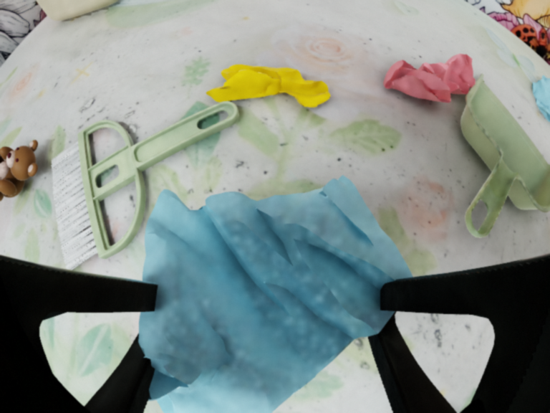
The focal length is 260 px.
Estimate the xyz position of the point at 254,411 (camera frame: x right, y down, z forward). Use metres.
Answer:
(-0.006, 0.063, 0.063)

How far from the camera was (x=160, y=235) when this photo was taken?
0.077 m

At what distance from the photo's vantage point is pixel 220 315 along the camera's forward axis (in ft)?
0.230

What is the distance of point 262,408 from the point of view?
0.063 meters

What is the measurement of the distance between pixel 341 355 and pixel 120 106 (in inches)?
9.35

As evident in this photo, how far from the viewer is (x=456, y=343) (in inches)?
4.93

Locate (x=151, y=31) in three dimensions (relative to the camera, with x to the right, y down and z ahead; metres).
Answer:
(-0.127, -0.179, 0.205)

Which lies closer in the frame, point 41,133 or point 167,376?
point 167,376

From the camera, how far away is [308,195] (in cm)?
6.6

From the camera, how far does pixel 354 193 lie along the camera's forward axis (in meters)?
0.069

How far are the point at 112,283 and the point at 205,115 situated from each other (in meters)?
0.142

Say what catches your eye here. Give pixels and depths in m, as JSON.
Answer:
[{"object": "yellow paper scrap", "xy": [248, 77], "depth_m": 0.159}, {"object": "light blue paper scrap", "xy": [321, 268], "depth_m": 0.064}, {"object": "light green hand brush", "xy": [127, 161], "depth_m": 0.155}, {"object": "small pink paper scrap", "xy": [451, 75], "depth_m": 0.174}, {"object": "light green dustpan", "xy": [501, 130], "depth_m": 0.170}]

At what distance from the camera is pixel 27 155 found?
0.139 metres

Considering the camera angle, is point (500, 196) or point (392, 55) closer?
point (500, 196)

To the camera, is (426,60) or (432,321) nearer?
(432,321)

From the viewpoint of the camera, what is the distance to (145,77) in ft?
0.604

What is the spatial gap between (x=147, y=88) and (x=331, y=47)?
0.518 feet

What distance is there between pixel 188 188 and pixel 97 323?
11.0 cm
